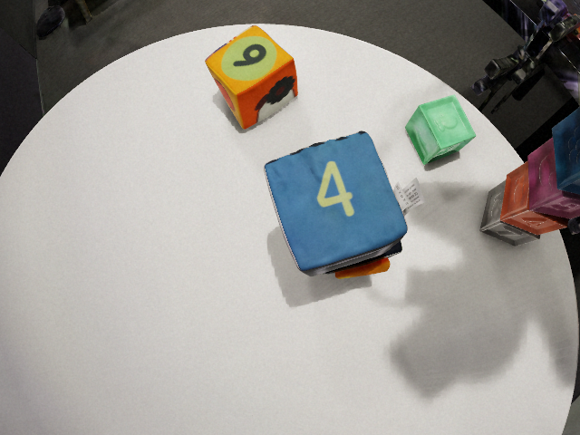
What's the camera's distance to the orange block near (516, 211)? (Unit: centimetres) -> Roughly 26.0 cm
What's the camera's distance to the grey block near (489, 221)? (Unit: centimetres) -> Roughly 32.8 cm
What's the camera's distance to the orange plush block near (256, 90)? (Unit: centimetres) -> Roughly 34.7 cm
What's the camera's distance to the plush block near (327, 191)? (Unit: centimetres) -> Roughly 21.5 cm
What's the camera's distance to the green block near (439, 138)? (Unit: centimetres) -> Roughly 32.7 cm
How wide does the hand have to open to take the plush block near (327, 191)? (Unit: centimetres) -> Roughly 7.7 cm
